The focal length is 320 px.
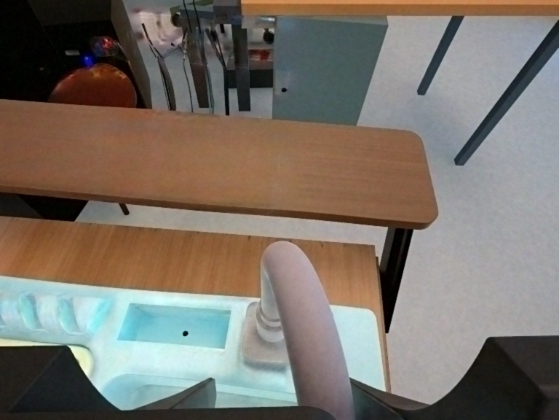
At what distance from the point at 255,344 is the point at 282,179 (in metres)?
0.174

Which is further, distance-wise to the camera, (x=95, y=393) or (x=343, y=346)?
(x=343, y=346)

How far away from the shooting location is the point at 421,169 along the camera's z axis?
0.368 m

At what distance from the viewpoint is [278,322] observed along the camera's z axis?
0.719ft

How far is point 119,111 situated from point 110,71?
844mm

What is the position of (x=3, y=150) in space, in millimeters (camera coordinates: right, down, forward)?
(-315, -68, 360)

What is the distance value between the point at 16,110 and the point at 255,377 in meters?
0.428

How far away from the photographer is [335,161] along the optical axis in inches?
14.57

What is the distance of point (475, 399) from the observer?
0.174ft

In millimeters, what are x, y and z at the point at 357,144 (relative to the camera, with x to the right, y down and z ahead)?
(95, -80, 386)

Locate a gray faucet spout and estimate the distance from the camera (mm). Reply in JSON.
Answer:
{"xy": [285, 287], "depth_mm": 113}

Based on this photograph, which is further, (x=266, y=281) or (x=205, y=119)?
(x=205, y=119)

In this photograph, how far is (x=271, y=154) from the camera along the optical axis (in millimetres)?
372

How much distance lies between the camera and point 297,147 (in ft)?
1.245

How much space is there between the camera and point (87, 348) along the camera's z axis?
0.869 ft

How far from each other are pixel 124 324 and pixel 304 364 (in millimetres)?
237

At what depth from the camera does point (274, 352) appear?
0.260 metres

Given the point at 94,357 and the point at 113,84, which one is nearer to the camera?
the point at 94,357
